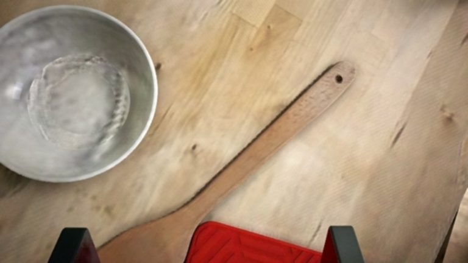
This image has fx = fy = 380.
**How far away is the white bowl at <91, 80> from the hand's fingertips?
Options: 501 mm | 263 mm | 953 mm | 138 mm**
263 mm

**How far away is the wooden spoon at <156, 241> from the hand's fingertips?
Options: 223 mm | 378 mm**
223 mm

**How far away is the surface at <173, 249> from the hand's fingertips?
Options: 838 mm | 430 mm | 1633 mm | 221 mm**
221 mm

